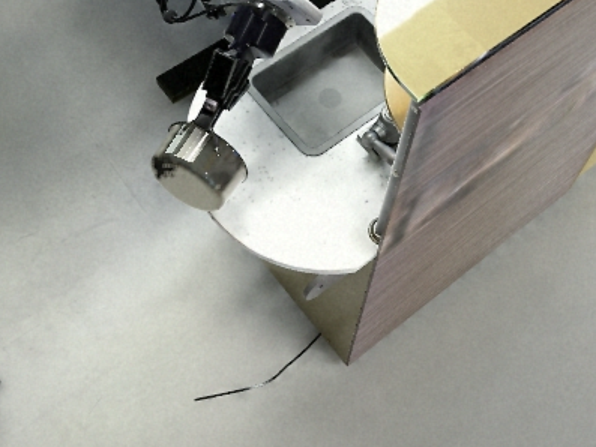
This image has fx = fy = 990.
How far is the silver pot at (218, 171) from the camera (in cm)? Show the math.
Actual span ≈ 11.9 cm
Edge pixels: (165, 138), (231, 196)
Span in pixels = √((231 − 165)² + (196 − 138)²) = 88 px
Depth = focal length × actual span ÷ span in pixels = 990 × 11.9 ÷ 88 = 133.9 cm
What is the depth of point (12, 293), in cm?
193.6
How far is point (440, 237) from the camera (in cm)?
160.5
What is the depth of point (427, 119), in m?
1.099
